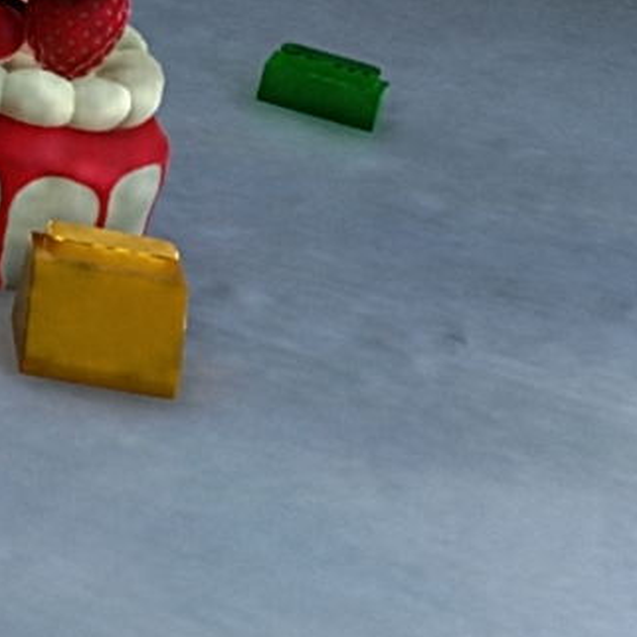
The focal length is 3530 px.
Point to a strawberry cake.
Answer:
[64, 139]

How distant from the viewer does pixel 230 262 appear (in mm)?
789

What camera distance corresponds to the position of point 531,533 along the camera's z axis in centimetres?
68.2

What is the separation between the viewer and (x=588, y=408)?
0.755m

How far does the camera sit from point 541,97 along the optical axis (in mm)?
983

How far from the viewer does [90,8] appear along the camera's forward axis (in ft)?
2.410

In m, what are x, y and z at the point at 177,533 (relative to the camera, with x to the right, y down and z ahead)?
(-0.026, 0.039, 0.641)

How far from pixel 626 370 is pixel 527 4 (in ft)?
1.035

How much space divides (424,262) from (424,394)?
0.088 metres

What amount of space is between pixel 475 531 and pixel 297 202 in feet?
0.596

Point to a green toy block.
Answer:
[311,88]

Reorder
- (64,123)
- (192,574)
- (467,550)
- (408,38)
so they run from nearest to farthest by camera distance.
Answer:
(192,574)
(467,550)
(64,123)
(408,38)

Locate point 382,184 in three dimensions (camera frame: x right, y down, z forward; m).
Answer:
(0.016, -0.033, 0.871)

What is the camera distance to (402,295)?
0.795m

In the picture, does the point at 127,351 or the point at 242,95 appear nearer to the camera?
the point at 127,351

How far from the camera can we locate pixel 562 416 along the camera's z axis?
747 millimetres

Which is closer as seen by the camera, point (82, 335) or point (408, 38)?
point (82, 335)

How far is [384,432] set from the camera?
2.340 feet

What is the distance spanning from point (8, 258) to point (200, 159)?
12.7 centimetres

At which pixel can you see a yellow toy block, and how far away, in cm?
(115,293), 70.3 cm
